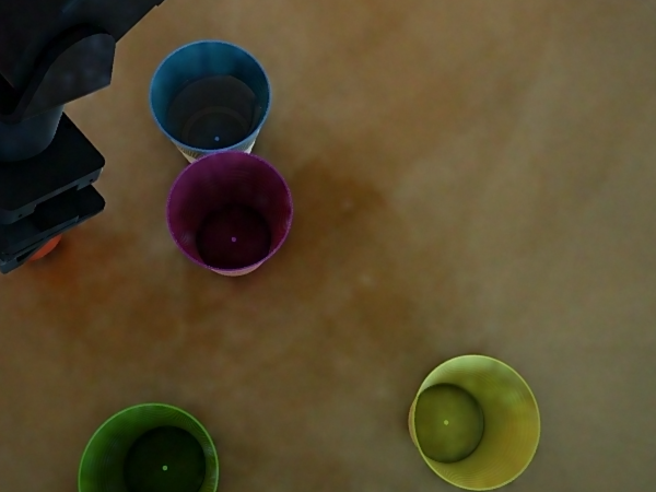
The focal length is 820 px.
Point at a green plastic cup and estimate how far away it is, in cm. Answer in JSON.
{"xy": [154, 483], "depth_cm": 52.8}
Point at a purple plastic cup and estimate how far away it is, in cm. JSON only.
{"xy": [230, 189], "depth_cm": 56.2}
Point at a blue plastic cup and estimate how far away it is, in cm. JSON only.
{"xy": [199, 86], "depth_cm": 56.0}
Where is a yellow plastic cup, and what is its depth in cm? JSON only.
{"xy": [488, 402], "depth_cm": 54.7}
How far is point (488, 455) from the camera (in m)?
0.53
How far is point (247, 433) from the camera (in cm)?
54.3
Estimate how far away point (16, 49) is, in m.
0.35
